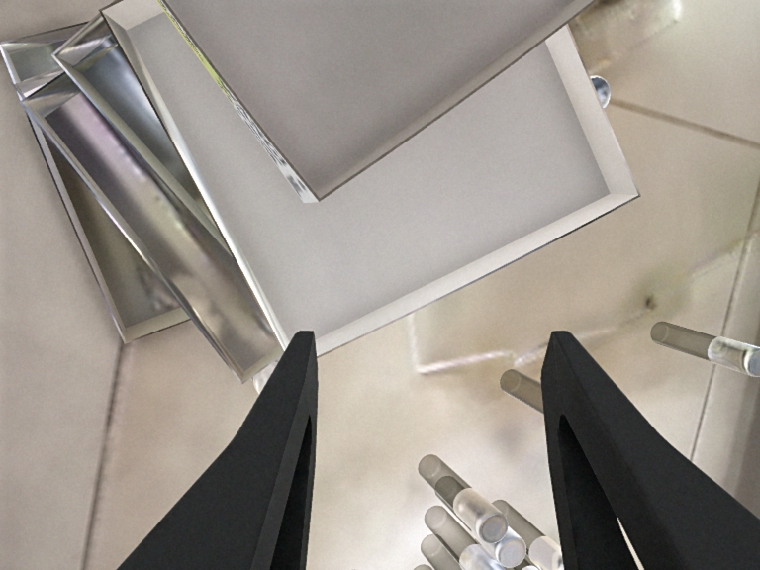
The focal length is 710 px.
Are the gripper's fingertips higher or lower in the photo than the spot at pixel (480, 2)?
lower
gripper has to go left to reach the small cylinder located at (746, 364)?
no
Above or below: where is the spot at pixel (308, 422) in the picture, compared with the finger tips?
below
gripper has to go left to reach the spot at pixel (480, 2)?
no
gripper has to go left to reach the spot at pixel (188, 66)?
yes
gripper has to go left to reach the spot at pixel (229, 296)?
yes
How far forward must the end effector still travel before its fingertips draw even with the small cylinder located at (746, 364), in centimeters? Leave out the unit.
17.0
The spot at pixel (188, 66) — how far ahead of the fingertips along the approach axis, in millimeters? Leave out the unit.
165
